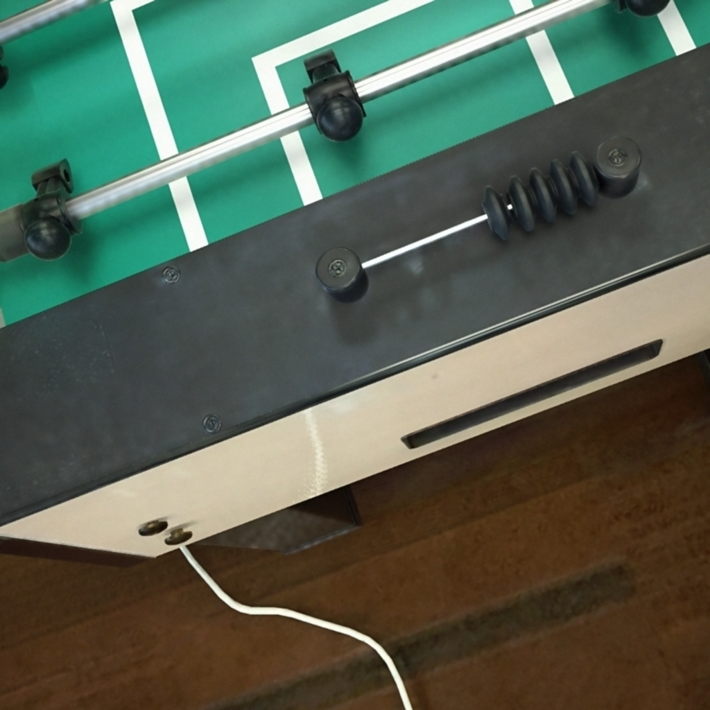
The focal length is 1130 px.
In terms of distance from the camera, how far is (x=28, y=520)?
693 mm

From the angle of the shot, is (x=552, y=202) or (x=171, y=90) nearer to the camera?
(x=552, y=202)

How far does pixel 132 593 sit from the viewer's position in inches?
60.70

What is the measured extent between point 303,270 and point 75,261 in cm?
23.7

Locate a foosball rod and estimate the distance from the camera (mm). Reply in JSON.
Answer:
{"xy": [20, 236], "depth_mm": 746}

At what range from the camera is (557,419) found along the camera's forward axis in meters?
1.484

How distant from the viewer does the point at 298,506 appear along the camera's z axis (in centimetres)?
110.4

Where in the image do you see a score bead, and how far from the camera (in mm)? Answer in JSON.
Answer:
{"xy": [502, 216], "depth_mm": 625}

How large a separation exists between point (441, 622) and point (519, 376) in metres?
0.755

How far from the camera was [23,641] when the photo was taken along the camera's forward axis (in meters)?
1.557

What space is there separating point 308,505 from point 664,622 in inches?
20.79

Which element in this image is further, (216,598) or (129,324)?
(216,598)

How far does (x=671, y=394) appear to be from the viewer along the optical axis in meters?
1.463

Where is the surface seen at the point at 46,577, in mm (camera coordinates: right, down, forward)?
(-429, 309, 1570)

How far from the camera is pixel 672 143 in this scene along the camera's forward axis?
0.650 metres

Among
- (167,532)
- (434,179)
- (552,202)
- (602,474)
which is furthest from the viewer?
(602,474)

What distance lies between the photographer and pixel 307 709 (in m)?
1.464

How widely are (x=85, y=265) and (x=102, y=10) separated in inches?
8.15

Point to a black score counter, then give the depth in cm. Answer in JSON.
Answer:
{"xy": [343, 276], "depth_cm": 63.4}

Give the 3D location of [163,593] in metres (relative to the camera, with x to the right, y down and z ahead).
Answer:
(-0.259, 0.324, 1.533)
